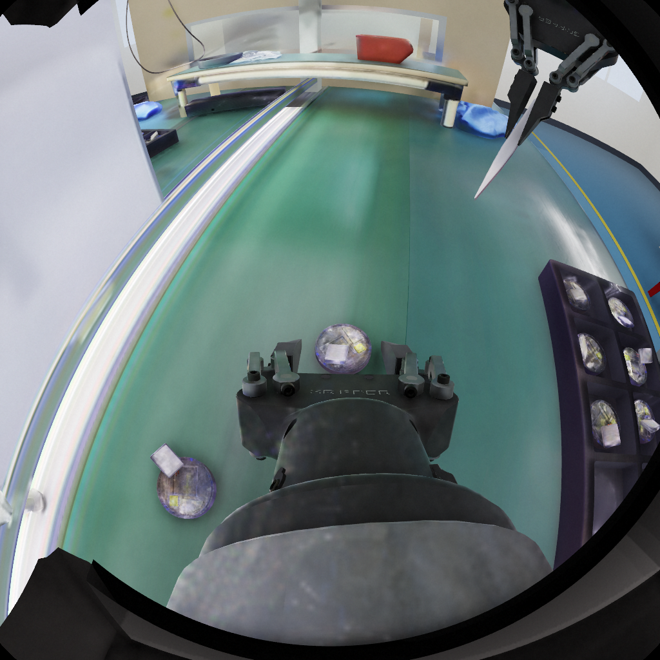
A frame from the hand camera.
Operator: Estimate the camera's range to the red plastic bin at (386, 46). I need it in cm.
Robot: 44.9 centimetres
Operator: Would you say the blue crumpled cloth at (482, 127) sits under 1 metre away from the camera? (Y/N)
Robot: Y
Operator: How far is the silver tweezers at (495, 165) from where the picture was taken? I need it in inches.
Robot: 7.6 inches
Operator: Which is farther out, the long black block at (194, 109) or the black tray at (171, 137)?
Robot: the long black block
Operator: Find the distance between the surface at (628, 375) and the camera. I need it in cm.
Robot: 19.1 centimetres
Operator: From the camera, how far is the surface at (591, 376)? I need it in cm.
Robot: 19.2 centimetres
